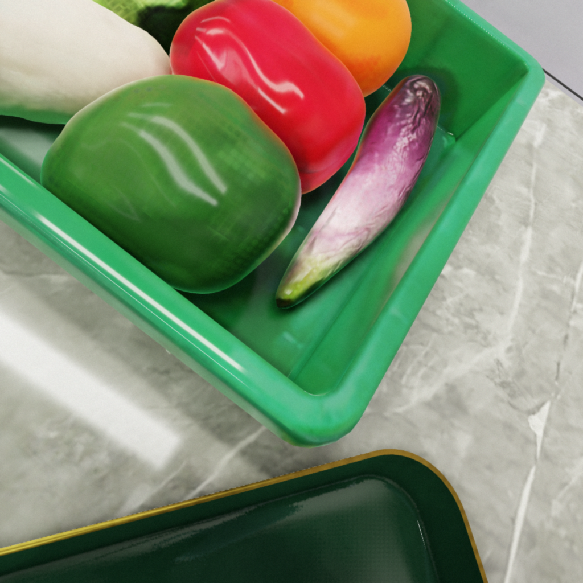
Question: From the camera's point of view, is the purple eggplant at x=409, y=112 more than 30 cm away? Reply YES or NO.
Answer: NO

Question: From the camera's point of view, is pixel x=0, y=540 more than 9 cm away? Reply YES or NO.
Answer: YES

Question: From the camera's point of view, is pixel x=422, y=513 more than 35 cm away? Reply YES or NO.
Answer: NO

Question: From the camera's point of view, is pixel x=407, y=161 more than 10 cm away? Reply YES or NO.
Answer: YES

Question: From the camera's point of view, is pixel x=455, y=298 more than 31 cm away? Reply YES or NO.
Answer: NO

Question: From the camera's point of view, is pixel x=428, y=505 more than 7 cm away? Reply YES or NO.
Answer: YES

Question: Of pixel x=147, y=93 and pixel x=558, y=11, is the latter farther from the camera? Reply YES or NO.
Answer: YES

